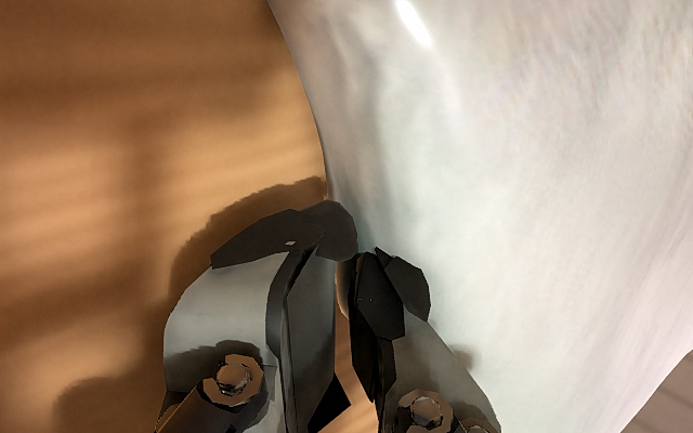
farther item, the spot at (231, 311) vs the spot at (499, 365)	The spot at (499, 365).
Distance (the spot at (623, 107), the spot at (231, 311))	4 inches.
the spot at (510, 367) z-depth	5 inches.
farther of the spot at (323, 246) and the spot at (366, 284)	The spot at (366, 284).
